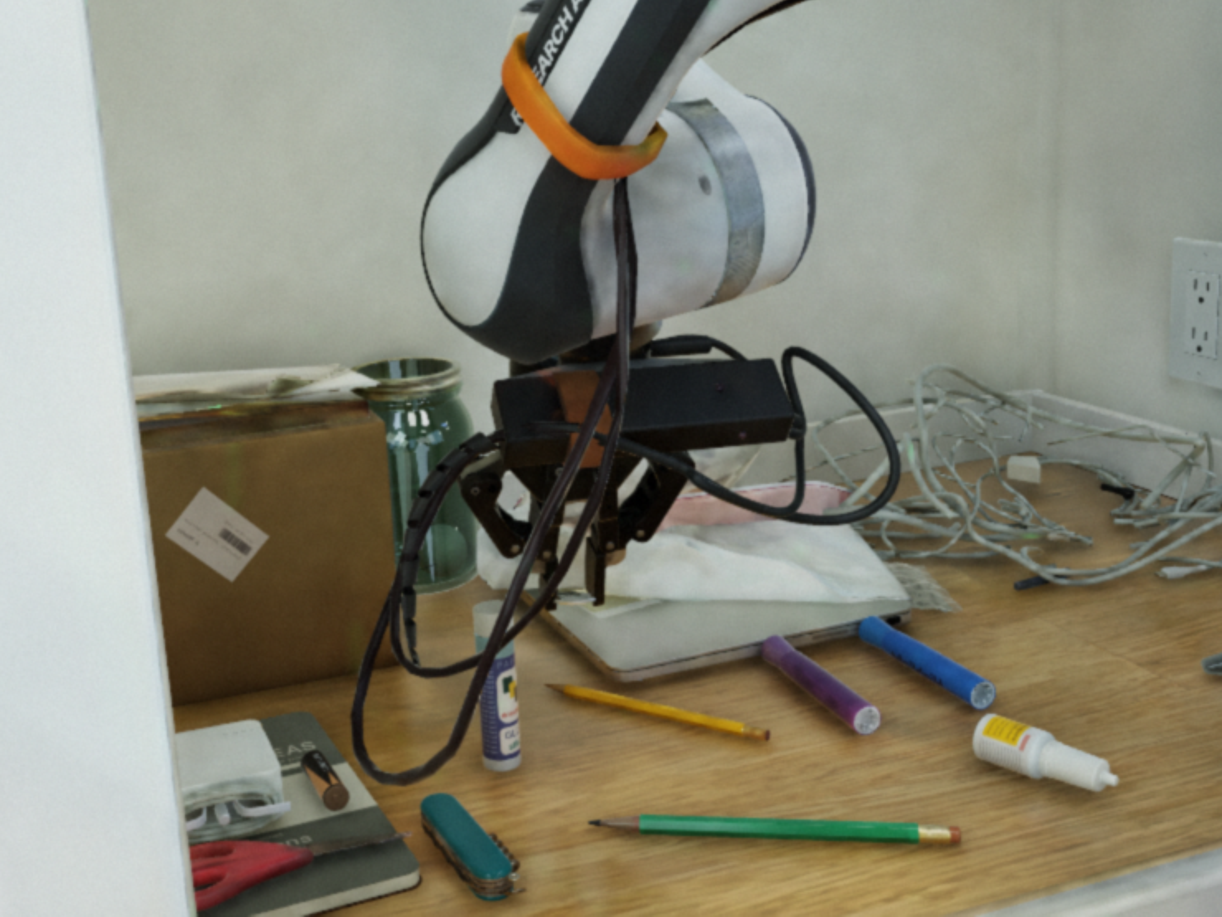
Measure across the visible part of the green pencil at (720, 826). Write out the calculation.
True size ≈ 18.3 cm
Endpoints: (588, 822), (960, 835)
Size in the image = √((960 − 588)² + (835 − 822)²) = 372 px
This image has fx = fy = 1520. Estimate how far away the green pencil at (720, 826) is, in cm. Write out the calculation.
Depth = focal length × true size / size in the image = 1520 × 18.3 / 372 = 74.8 cm
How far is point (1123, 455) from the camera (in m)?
1.29
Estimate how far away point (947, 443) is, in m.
1.38
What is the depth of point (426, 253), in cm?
66.2
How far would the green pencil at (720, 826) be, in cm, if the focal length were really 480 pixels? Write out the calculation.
Depth = focal length × true size / size in the image = 480 × 18.3 / 372 = 23.6 cm
